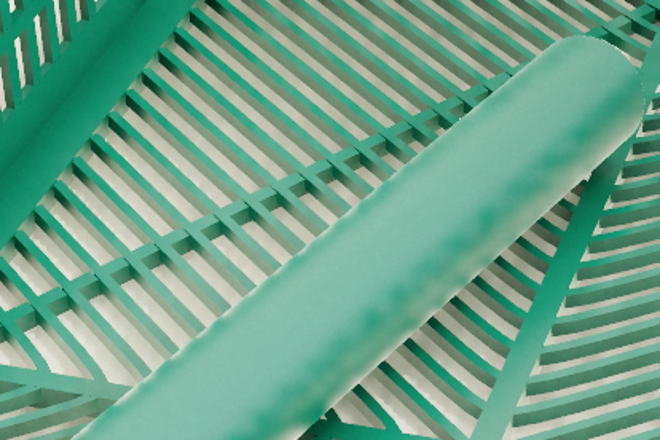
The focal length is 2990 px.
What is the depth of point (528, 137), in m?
0.475
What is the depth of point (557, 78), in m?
0.489
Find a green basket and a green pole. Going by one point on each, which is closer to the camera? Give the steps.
Green basket: pixel (80, 96), depth ≈ 53.6 cm
Green pole: pixel (518, 150), depth ≈ 47.2 cm
Depths: 47.2 < 53.6
Answer: green pole
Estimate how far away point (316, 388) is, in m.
0.424
